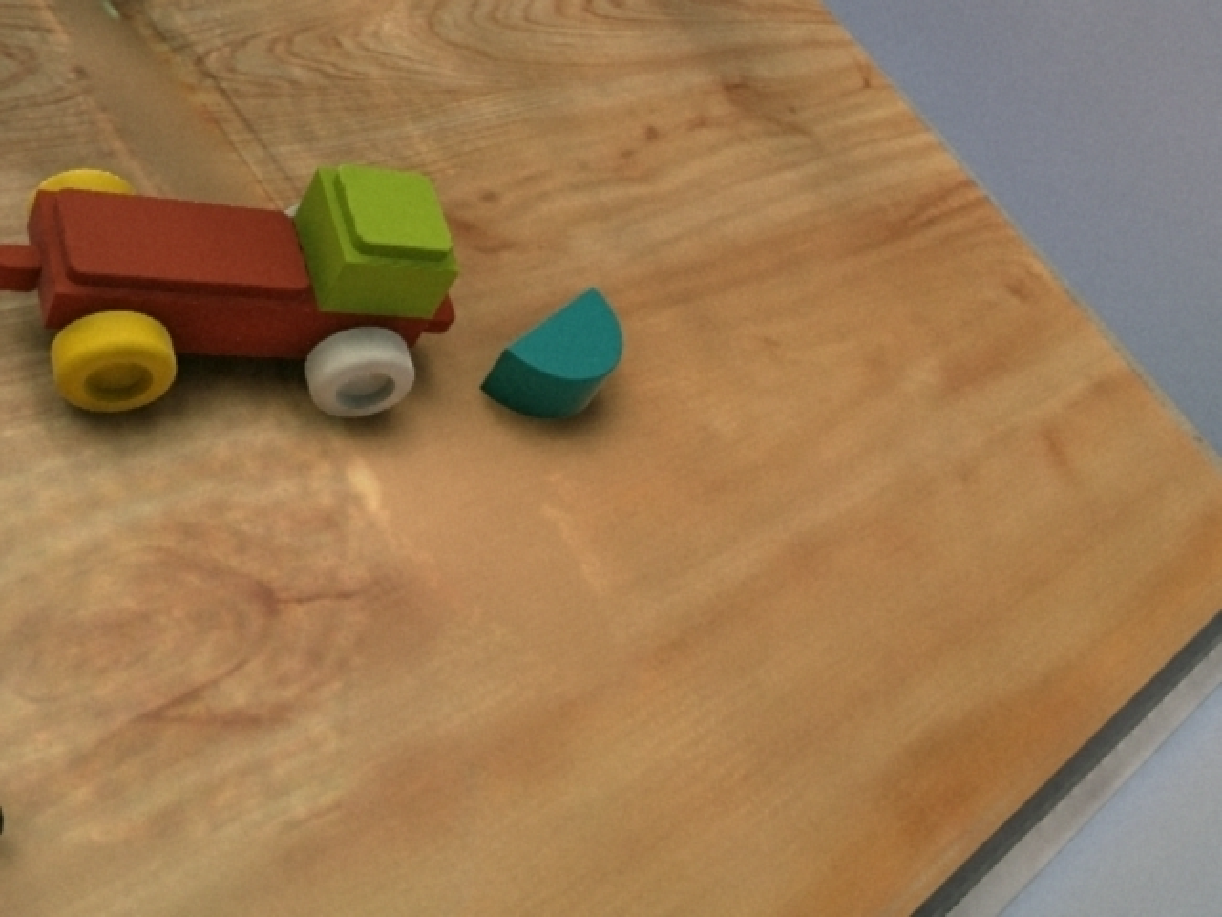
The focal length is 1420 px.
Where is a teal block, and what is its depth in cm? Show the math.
Position in the image: (550, 390)
Edges: (532, 328), (586, 405)
Size in the image = sqrt((586 - 532)^2 + (405 - 328)^2) = 94 px
Physical size: about 2.9 cm
Depth = focal length * physical size / size in the image = 1420 * 2.9 / 94 = 43.8 cm
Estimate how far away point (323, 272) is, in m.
0.357
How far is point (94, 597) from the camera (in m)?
0.318
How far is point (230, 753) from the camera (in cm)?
31.3
